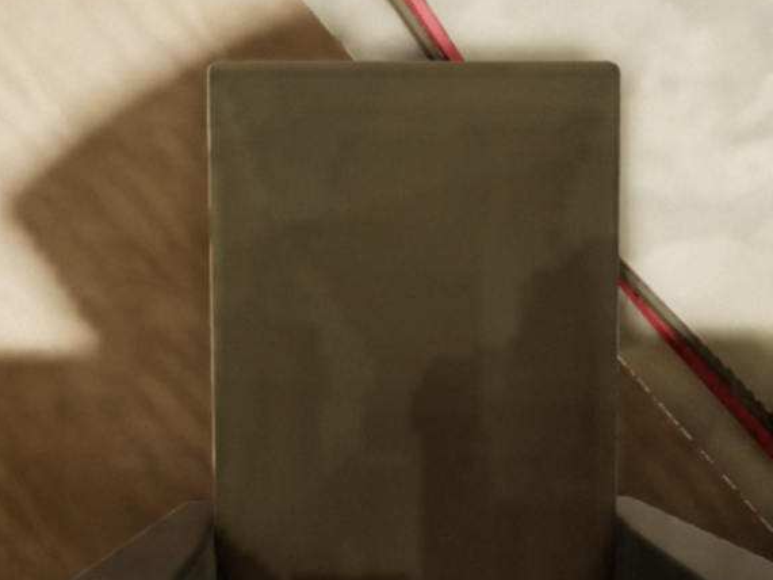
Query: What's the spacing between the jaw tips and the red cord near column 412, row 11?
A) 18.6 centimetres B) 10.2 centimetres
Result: B
